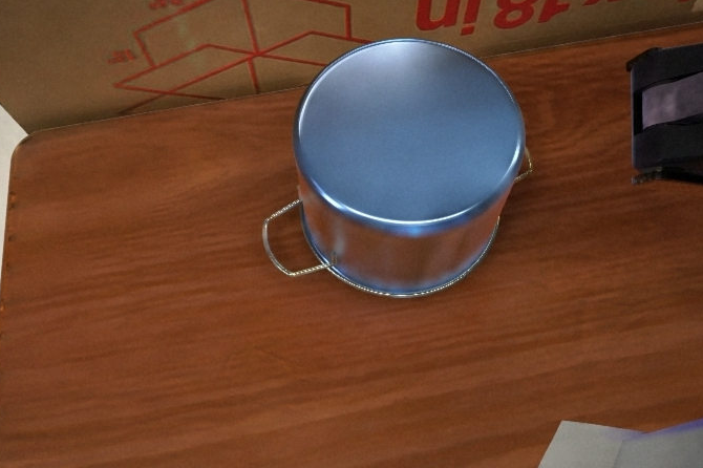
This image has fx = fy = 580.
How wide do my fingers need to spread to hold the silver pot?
8.2cm
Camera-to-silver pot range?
20.7cm
